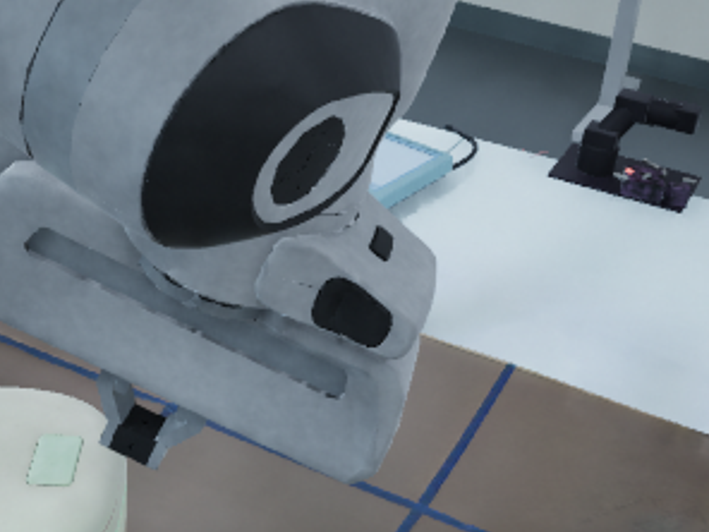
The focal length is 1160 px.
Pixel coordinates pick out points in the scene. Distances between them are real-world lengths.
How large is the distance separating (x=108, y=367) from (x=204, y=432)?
0.535 metres

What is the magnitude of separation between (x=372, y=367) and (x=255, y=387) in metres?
0.055

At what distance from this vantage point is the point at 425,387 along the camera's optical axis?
1.111 metres

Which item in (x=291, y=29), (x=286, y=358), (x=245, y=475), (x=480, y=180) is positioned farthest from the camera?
(x=480, y=180)

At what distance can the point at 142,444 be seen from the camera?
1.726ft

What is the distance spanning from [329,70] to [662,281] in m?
1.241

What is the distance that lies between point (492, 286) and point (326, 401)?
0.978 metres

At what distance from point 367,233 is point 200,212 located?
5.69 inches

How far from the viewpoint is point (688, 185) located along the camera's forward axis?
1.676 meters

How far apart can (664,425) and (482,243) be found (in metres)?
0.497

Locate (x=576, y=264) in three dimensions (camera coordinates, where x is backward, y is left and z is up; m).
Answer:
(-1.515, -0.289, 0.002)

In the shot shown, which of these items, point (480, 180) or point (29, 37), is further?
point (480, 180)

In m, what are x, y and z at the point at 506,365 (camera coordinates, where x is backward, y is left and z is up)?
(-1.155, -0.151, -0.098)

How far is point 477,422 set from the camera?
1.071m

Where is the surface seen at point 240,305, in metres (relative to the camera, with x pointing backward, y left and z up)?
(-0.447, 0.043, -0.015)

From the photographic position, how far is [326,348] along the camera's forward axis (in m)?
0.463

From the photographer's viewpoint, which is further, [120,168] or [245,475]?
[245,475]

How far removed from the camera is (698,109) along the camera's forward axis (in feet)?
5.666

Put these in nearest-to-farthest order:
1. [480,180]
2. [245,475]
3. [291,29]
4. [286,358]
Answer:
[291,29] < [286,358] < [245,475] < [480,180]

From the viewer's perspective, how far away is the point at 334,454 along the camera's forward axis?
49.7cm

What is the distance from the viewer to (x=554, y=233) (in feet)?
5.199

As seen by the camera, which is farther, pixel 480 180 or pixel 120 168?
pixel 480 180

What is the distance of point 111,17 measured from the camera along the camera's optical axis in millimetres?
312
